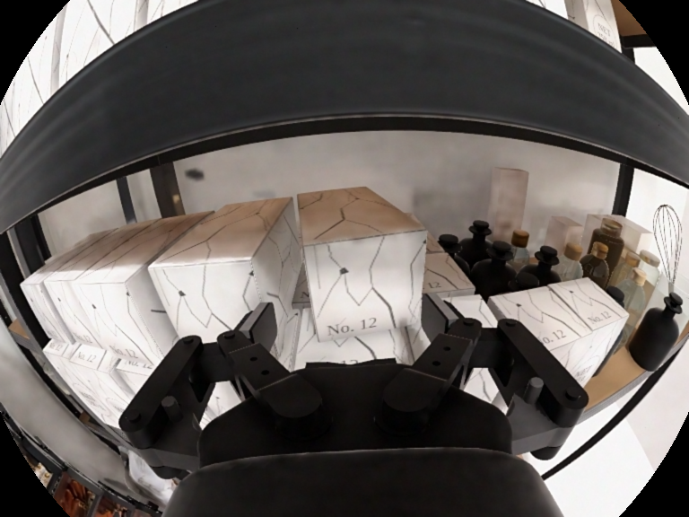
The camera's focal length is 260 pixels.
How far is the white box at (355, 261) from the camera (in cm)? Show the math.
True size ≈ 7.5 cm
Edges: (306, 268), (425, 253)
Size in pixels = √((425 − 306)² + (268 − 253)²) = 120 px
Distance = focal length × true size ÷ size in pixels = 260 × 7.5 ÷ 120 = 16.2 cm
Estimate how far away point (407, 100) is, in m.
0.062
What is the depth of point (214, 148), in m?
0.427
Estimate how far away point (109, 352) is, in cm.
15.6
